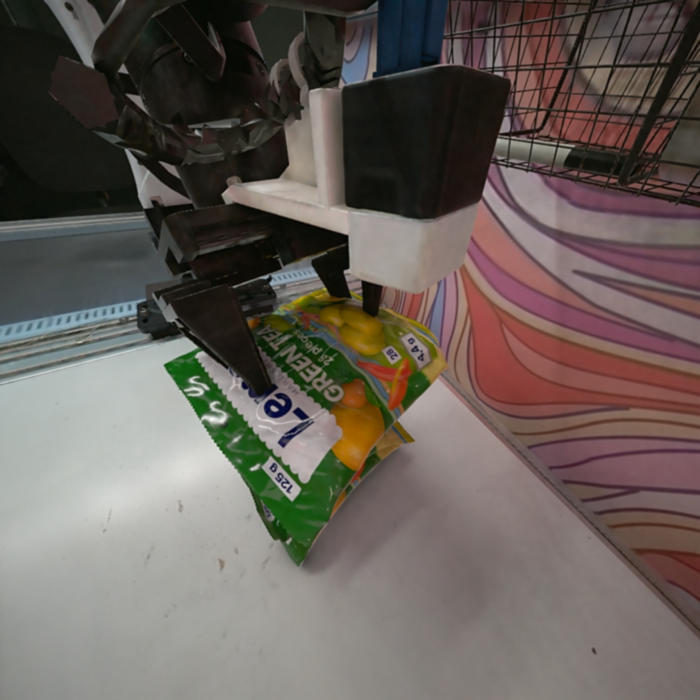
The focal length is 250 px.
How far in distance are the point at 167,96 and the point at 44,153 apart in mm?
1943

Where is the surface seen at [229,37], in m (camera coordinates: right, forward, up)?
(-0.047, 0.097, 0.121)

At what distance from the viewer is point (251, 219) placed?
0.11 metres

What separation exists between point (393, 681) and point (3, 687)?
244 millimetres

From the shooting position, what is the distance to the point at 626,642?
190 millimetres

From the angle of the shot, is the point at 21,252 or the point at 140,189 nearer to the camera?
the point at 140,189

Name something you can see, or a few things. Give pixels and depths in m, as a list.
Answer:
- yellow-green snack bag [370, 372]: 0.141 m
- black wire basket [688, 42]: 0.074 m

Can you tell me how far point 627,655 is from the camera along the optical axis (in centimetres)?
18.5

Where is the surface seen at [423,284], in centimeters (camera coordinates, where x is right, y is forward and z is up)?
(2.1, 7.1, 1.8)

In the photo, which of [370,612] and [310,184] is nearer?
[310,184]

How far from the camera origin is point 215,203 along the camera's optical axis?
4.34 inches

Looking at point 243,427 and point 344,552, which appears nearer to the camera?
point 243,427

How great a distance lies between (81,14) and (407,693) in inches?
22.93

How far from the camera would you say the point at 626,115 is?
0.09m

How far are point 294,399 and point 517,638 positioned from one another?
0.825ft

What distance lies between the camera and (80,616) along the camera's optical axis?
0.18 metres

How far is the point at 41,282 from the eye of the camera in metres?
0.45

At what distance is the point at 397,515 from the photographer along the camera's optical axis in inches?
9.28
